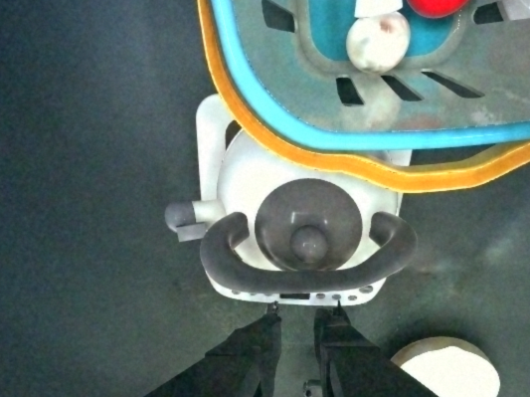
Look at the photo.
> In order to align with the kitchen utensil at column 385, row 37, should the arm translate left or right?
Right.
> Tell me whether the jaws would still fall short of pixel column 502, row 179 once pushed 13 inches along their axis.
No.
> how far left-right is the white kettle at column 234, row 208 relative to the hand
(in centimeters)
Left: 3.8 centimeters.
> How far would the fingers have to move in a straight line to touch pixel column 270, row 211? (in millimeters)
70 millimeters.
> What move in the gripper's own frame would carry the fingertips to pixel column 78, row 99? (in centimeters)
Left: 17.3 centimeters; up: 6.4 centimeters; forward: 17.5 centimeters.
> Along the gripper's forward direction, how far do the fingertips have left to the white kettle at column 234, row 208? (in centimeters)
8.1 centimeters.
